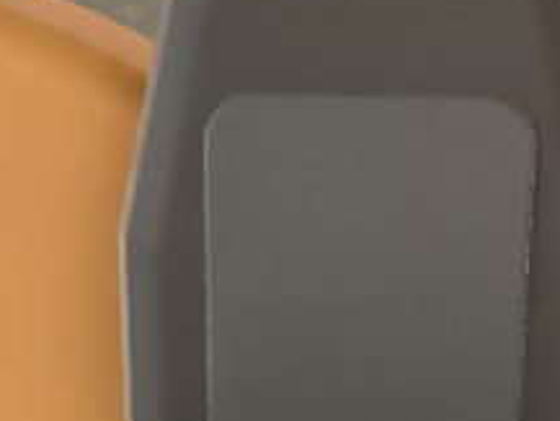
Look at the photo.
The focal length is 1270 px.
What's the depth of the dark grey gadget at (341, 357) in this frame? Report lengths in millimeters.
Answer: 96mm.
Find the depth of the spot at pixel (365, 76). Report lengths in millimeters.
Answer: It's roughly 90mm from the lens.
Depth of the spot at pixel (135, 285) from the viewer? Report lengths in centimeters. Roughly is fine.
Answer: Around 10cm.
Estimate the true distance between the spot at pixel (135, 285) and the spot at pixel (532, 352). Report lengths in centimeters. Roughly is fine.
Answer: It's about 3cm.
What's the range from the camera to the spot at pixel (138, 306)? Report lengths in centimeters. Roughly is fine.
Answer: Somewhere near 10cm.
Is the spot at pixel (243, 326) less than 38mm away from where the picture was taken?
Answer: No
